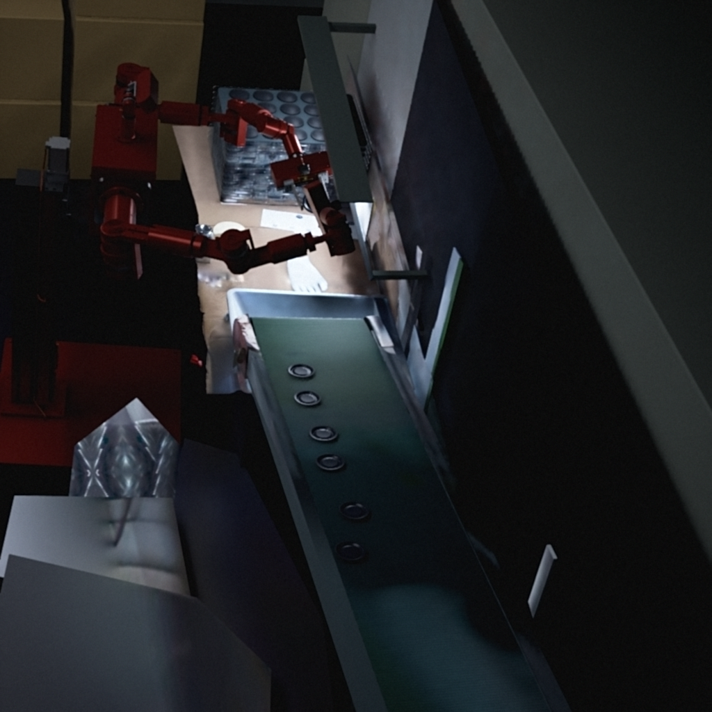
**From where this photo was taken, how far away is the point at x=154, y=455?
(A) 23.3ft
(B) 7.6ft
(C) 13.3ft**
C

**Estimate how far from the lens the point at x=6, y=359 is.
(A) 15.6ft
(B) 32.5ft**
A

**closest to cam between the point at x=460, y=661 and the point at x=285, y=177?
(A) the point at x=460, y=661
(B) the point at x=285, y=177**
A

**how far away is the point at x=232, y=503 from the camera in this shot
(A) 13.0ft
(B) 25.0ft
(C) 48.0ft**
A

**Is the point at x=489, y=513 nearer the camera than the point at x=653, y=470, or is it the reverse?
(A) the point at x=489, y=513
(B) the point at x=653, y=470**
B

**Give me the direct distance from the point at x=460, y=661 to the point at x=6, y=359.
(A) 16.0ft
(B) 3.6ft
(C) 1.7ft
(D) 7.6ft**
D

